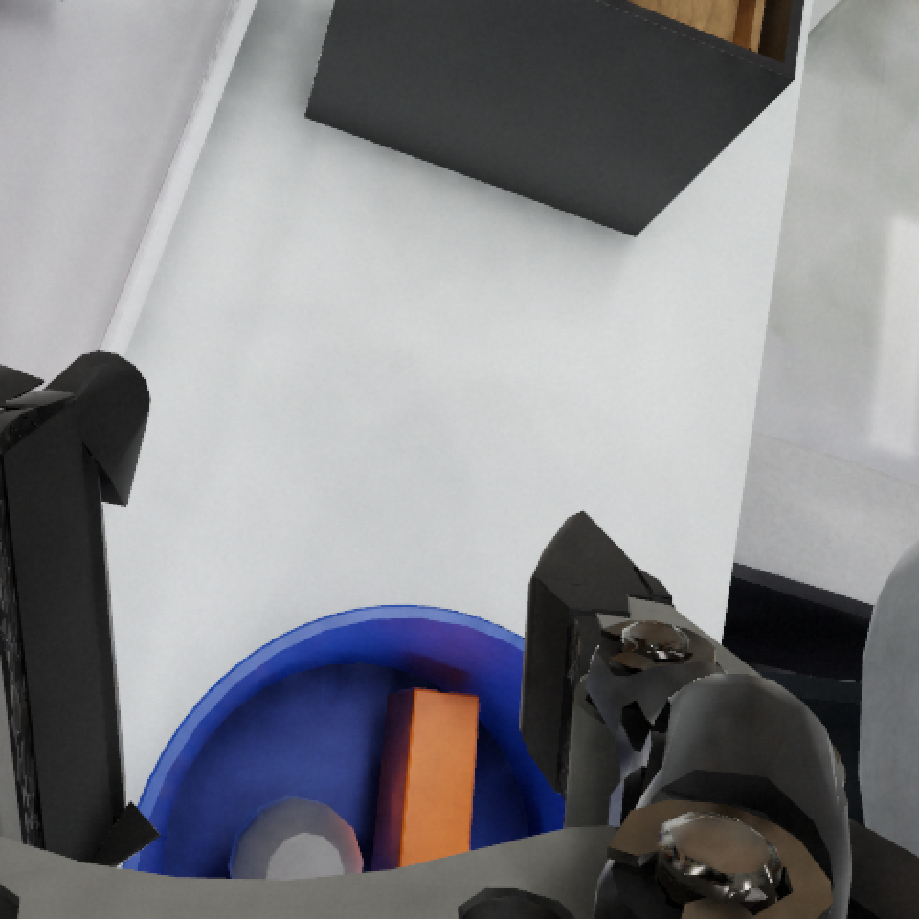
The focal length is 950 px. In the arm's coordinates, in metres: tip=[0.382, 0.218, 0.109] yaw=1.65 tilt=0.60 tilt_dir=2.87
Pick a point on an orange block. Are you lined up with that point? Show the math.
Orange block: at (410, 768)
Going straight down, the gripper lands at: (236, 654)
Offset right in the image ~ 0.043 m
Offset up in the image ~ -0.031 m
Image right, in the arm's axes = (cos(yaw), sin(yaw)) = (cos(1.65), sin(1.65)) = (-0.079, 0.997)
Image up, in the arm's axes = (-sin(yaw), cos(yaw)) = (-0.997, -0.079)
Move = offset right * image right + offset up * image up = 0.043 * (-0.079, 0.997) + (-0.031) * (-0.997, -0.079) = (0.028, 0.045) m
Target = tip + move = (0.382, 0.218) + (0.028, 0.045) = (0.410, 0.263) m
Distance to move = sqrt(0.028**2 + 0.045**2) = 0.053 m
Lined up (within 0.02 m)? 0.053 >= 0.02, so no
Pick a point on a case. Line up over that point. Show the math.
Case: at (456, 81)
Going straight down, the gripper lands at: (236, 654)
Offset right in the image ~ 0.058 m
Offset up in the image ~ 0.173 m
Image right, in the arm's axes = (cos(yaw), sin(yaw)) = (cos(1.65), sin(1.65)) = (-0.079, 0.997)
Image up, in the arm's axes = (-sin(yaw), cos(yaw)) = (-0.997, -0.079)
Move = offset right * image right + offset up * image up = 0.058 * (-0.079, 0.997) + 0.173 * (-0.997, -0.079) = (-0.177, 0.044) m
Target = tip + move = (0.382, 0.218) + (-0.177, 0.044) = (0.205, 0.262) m
Distance to move = sqrt((-0.177)**2 + 0.044**2) = 0.182 m
Lined up before the move (within 0.02 m)? 0.182 >= 0.02, so no
